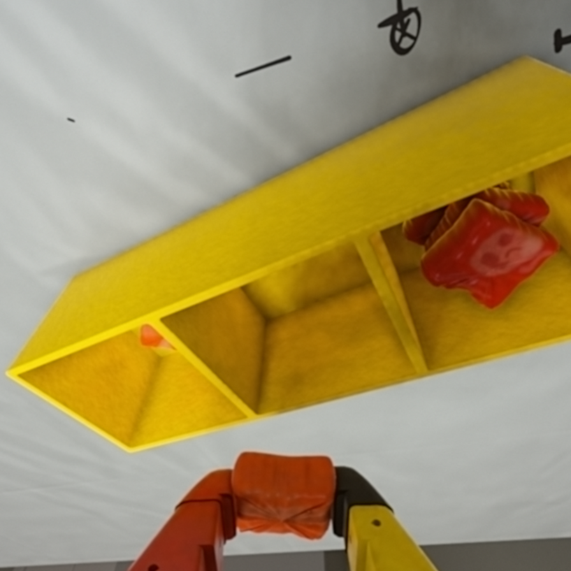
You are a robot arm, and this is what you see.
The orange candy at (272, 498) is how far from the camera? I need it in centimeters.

7.3 centimeters, roughly.

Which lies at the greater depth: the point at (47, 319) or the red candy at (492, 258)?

The point at (47, 319) is more distant.

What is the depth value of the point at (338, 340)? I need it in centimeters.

That's 11.5 centimeters.

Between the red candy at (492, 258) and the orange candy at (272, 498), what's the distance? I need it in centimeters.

~6.6 centimeters

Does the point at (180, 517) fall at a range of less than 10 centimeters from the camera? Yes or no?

yes

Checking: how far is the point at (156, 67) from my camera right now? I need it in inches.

Approximately 3.5 inches.

